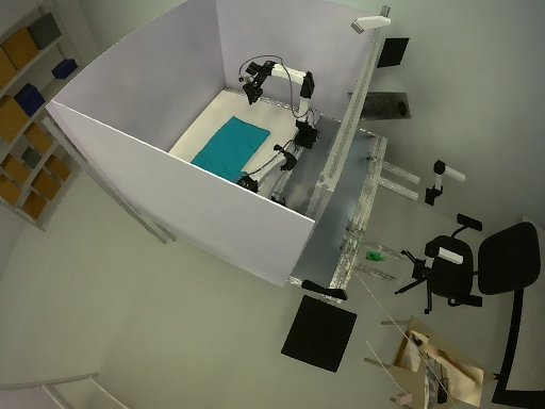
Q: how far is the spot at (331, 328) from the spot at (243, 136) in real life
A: Around 1.260 m.
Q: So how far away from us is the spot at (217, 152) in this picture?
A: Around 1.528 m.
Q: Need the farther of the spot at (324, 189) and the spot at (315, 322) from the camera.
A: The spot at (315, 322).
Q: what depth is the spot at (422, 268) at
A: Around 1.136 m.
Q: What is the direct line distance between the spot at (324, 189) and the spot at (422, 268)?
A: Around 1.095 m.
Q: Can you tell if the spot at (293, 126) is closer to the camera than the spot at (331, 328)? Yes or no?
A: No.
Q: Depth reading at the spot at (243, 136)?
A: Around 1.586 m.
